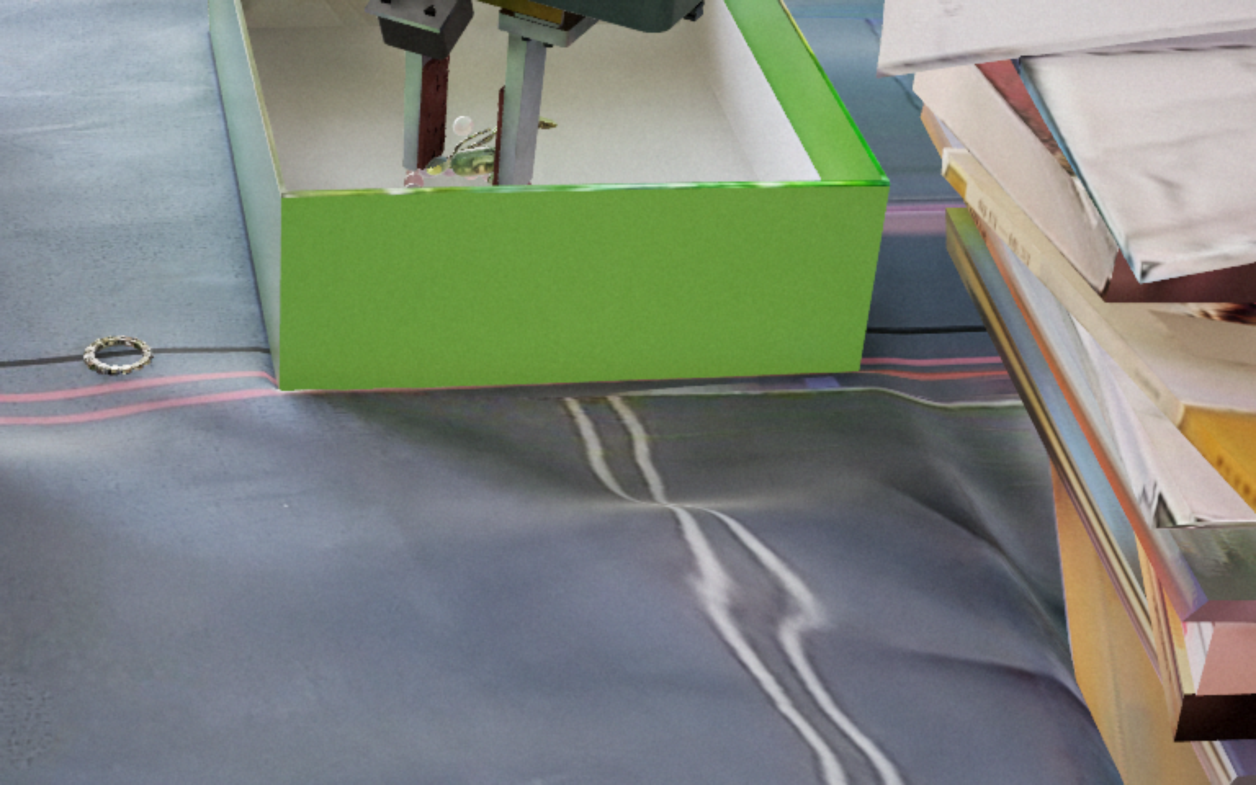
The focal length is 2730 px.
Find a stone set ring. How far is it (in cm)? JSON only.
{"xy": [149, 355], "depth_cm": 91.0}
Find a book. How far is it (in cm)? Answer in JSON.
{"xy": [1196, 386], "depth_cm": 73.5}
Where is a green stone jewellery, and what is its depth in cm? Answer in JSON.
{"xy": [471, 159], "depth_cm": 94.8}
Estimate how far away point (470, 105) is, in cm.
108.7
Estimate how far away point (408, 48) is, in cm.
88.6
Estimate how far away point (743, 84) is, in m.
1.075
